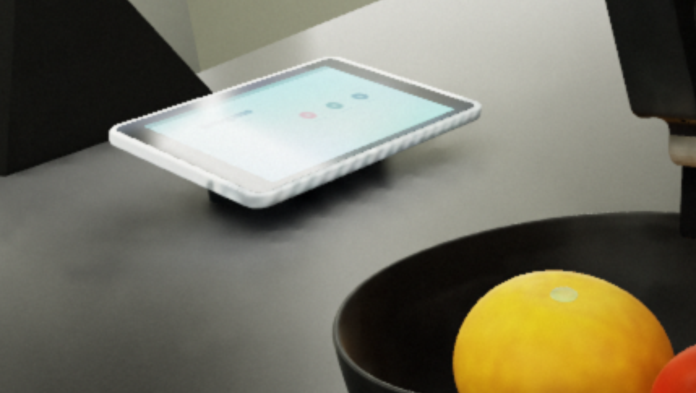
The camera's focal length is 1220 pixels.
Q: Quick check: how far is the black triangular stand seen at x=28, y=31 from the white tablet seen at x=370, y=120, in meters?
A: I'd say 0.442 m.
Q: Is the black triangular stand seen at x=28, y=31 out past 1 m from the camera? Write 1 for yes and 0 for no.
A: 1
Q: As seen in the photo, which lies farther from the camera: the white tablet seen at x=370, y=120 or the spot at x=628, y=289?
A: It's the white tablet seen at x=370, y=120.
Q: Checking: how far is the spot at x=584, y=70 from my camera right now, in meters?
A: I'd say 1.282 m.
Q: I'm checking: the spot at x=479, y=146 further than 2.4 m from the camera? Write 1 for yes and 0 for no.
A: 0
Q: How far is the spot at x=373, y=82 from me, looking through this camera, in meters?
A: I'd say 1.085 m.
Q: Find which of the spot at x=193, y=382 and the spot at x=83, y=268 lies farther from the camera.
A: The spot at x=83, y=268.
